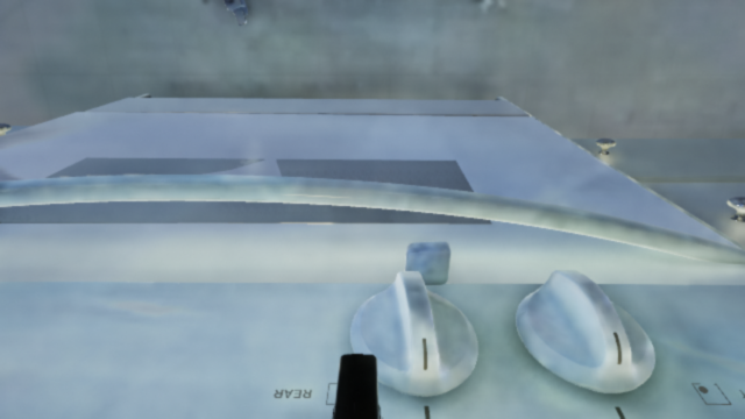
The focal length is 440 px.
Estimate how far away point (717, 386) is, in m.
0.181
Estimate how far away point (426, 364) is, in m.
0.168
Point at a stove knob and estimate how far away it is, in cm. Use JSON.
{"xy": [430, 356], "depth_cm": 16.8}
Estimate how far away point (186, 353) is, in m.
0.196
